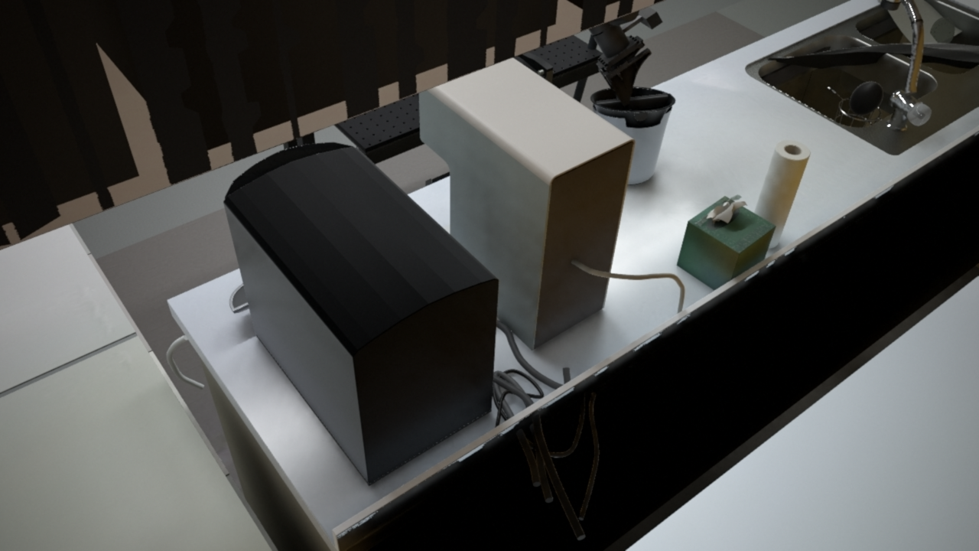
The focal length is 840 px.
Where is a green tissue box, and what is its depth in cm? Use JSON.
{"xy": [724, 229], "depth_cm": 154.3}
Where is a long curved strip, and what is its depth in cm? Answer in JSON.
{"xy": [827, 57], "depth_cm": 226.2}
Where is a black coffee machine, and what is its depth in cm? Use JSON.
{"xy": [353, 350], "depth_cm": 105.3}
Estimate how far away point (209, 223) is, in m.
2.949
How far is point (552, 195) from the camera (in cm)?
122.7
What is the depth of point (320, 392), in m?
1.259
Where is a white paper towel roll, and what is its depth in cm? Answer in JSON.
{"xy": [776, 207], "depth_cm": 160.6}
